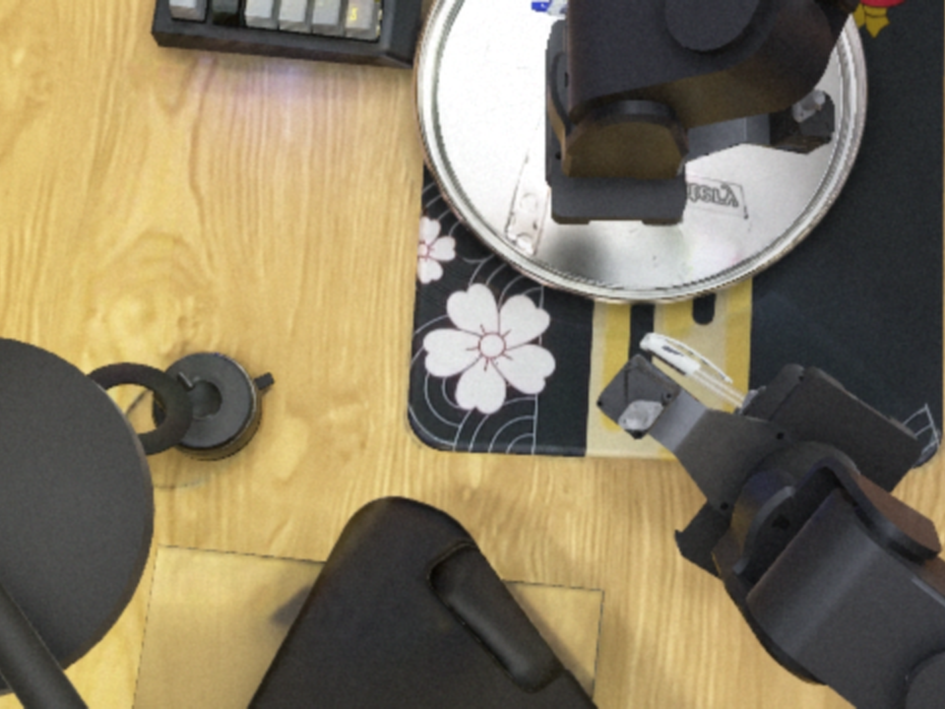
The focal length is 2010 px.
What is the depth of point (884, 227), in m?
1.13
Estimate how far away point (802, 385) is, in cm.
86.7
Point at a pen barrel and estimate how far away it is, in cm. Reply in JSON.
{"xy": [731, 394], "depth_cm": 96.4}
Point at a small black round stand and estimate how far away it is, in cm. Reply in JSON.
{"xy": [191, 396], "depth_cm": 109.1}
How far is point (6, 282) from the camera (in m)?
1.13
